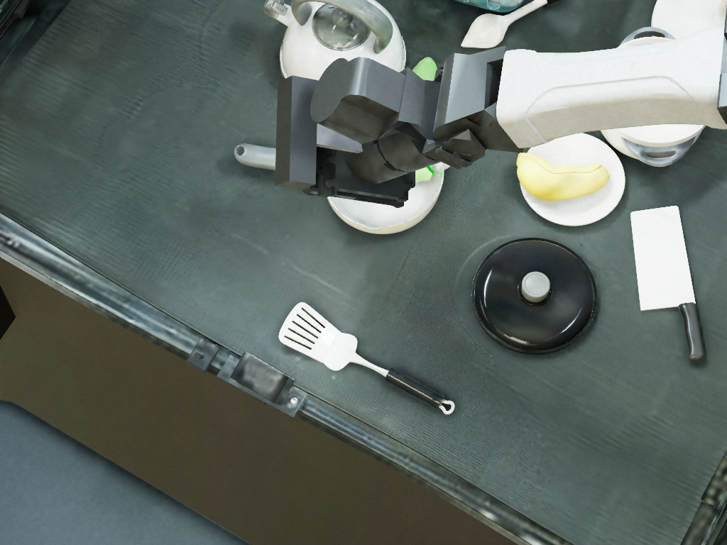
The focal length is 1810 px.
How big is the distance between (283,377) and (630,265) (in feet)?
1.162

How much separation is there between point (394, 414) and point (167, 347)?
0.737ft

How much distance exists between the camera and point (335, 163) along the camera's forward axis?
61.36 inches

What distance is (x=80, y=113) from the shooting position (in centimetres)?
178.7

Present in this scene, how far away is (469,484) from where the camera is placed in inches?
64.34

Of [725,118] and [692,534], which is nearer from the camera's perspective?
[725,118]

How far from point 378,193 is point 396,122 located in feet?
0.457

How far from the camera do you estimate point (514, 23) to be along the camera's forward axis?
1.825 m

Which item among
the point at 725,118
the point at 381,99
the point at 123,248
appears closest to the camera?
the point at 725,118

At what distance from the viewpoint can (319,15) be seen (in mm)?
1746

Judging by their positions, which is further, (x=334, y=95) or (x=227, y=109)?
(x=227, y=109)

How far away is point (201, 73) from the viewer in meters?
1.804

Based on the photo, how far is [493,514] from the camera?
1.623m

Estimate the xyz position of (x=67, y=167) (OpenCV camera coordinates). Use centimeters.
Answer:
(-28.8, -10.2, 176.3)

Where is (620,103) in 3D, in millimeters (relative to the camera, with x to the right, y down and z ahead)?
(194, -128, 1368)

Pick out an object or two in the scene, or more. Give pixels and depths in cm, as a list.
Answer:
- white toy slotted spatula [343, 353]: 167.9 cm
- toy cleaver [664, 252]: 171.7 cm
- toy spoon [479, 31]: 180.7 cm
- toy banana [570, 181]: 171.3 cm
- black round lid [542, 306]: 168.4 cm

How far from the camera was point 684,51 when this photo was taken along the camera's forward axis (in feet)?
4.418

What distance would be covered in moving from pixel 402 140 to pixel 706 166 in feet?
1.333
